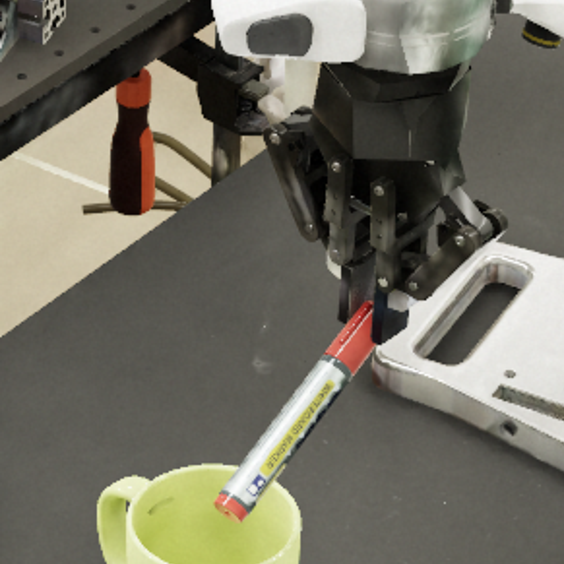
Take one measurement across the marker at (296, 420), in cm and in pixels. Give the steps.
Real size: about 9.5 cm
Opposite edges: (225, 515), (341, 361)
Apparent size = sqrt((341 - 225)^2 + (515 - 361)^2) = 193 px
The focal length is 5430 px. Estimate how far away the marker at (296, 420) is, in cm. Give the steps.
Depth = focal length * real size / apparent size = 5430 * 9.5 / 193 = 267.3 cm
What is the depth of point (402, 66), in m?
2.51
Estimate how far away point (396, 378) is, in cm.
289.7
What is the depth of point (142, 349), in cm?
291.9
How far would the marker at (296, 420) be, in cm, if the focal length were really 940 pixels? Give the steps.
Depth = focal length * real size / apparent size = 940 * 9.5 / 193 = 46.3 cm
